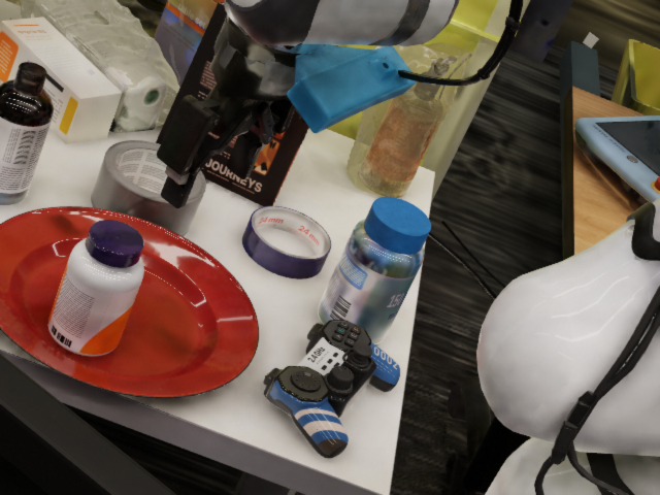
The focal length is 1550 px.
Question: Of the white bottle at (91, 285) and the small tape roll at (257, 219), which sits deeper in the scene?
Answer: the small tape roll

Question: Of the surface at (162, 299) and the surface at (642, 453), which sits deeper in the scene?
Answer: the surface at (162, 299)

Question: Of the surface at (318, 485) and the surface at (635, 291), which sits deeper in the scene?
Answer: the surface at (318, 485)

